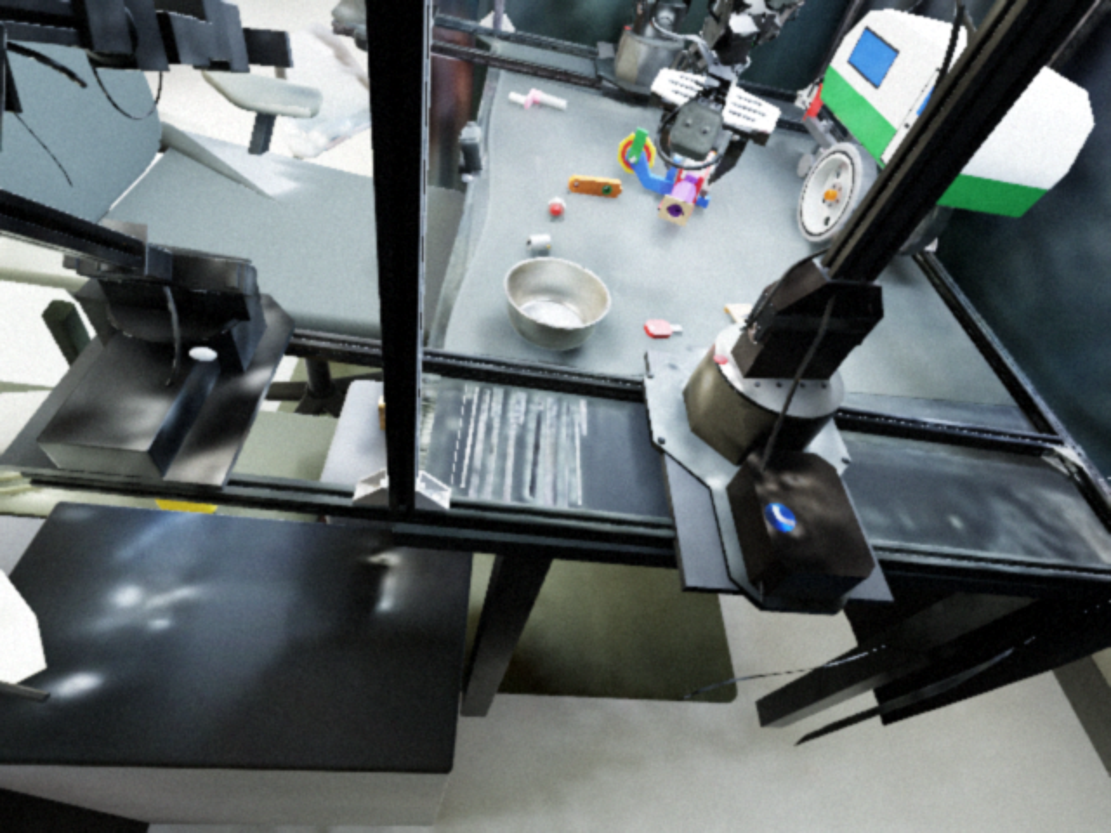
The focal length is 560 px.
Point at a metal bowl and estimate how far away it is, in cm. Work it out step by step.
Location: (542, 294)
Opposite edges: (505, 279), (596, 325)
Size in the image = √((596 − 505)² + (325 − 279)²) = 102 px
True size ≈ 11.2 cm
Depth = focal length × true size ÷ size in the image = 560 × 11.2 ÷ 102 = 61.5 cm
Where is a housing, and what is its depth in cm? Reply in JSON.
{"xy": [681, 195], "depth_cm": 78.8}
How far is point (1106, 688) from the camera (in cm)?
124.2
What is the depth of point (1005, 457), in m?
0.65
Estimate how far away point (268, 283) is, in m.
0.84
